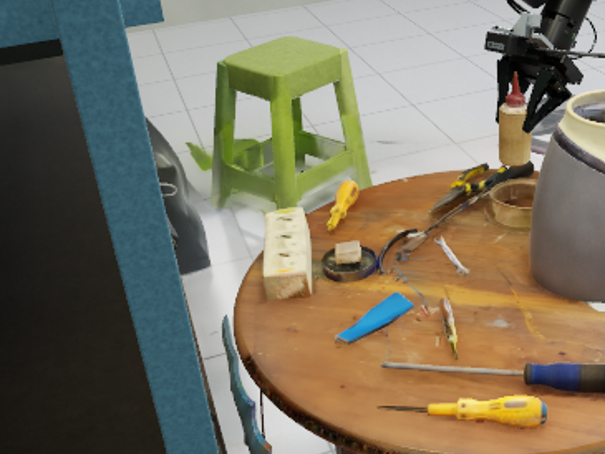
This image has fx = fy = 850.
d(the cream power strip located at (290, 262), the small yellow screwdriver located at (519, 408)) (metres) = 0.350
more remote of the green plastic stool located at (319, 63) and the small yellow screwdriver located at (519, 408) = green plastic stool
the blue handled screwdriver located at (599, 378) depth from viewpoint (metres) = 0.797
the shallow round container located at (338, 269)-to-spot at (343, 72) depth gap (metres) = 1.409
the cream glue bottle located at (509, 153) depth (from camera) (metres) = 1.091
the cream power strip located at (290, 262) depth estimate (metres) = 1.029
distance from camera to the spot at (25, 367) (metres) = 0.902
